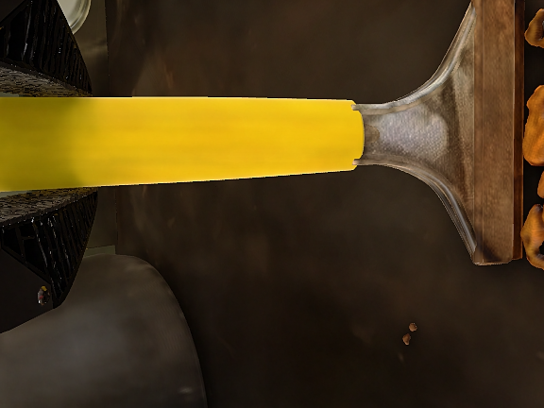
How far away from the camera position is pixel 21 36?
14.2 cm

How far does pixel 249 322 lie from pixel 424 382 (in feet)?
0.482

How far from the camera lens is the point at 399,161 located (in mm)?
193

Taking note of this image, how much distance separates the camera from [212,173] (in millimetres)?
181

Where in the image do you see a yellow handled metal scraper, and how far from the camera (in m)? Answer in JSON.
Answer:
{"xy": [54, 144], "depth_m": 0.166}

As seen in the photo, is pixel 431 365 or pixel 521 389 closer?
pixel 521 389

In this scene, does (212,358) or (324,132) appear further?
(212,358)

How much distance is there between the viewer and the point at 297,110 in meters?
0.183

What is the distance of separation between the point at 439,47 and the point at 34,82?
16.1 centimetres

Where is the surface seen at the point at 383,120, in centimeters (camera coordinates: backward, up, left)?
(-19.1, 2.8, -3.7)

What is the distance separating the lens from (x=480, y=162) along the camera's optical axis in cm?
20.4

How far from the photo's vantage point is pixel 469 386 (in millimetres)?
244

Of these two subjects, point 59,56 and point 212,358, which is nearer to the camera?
point 59,56

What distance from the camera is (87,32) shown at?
53.0 cm

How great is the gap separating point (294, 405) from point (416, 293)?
0.131m

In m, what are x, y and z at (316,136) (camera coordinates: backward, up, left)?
(-0.182, 0.021, -0.014)

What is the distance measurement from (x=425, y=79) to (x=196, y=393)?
0.293 meters

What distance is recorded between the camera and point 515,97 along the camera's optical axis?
0.210m
